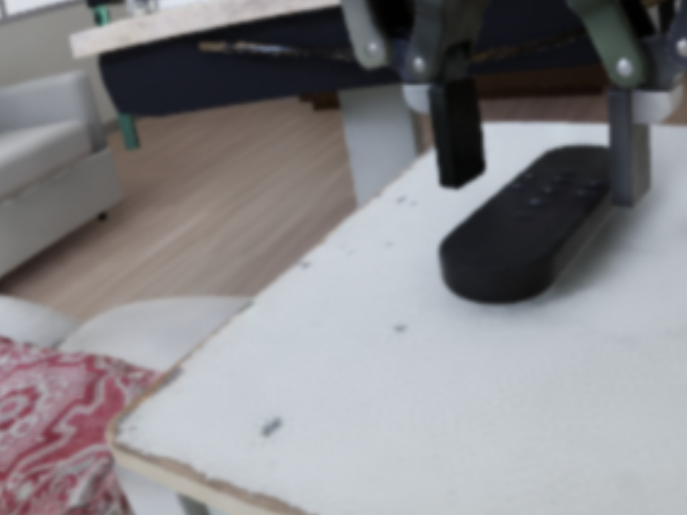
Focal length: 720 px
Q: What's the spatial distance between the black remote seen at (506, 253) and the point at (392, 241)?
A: ~61 millimetres
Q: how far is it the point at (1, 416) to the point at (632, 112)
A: ~487 millimetres
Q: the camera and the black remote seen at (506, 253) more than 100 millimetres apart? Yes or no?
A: Yes
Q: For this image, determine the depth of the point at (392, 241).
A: ~254 millimetres
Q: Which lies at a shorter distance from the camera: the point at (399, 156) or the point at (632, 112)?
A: The point at (632, 112)
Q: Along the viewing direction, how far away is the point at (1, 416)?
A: ~498 millimetres
